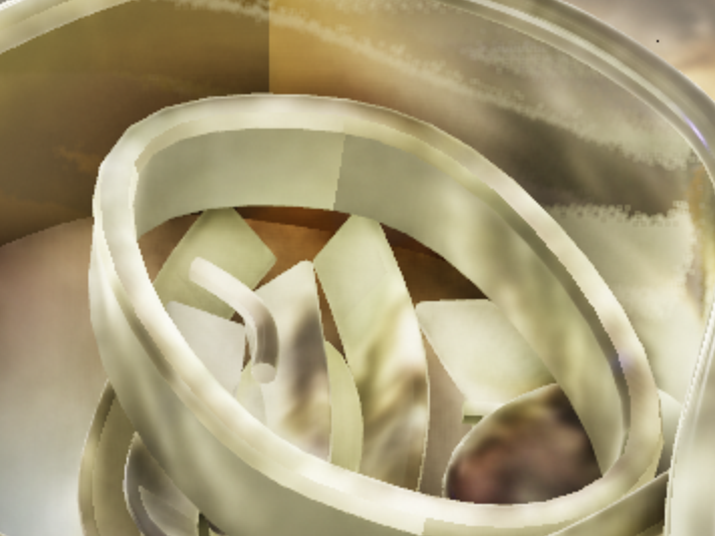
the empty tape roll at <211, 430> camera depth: 0.370 meters
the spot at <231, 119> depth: 0.408 meters
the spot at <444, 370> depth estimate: 0.418 meters
